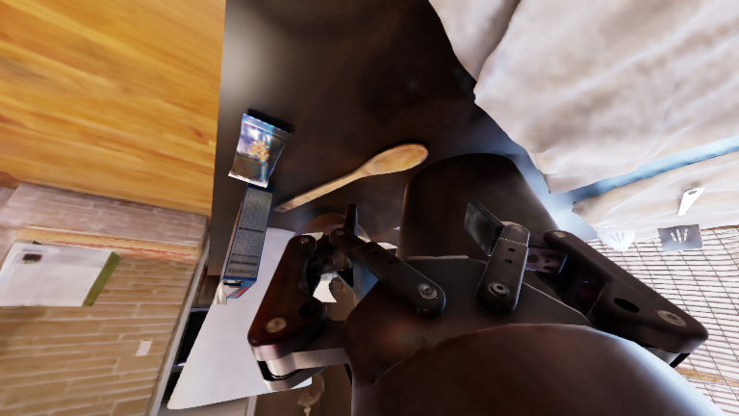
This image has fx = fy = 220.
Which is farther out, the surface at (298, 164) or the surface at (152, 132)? surface at (152, 132)
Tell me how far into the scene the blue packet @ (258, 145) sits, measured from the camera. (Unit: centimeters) 23.2
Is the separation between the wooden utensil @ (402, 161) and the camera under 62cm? yes
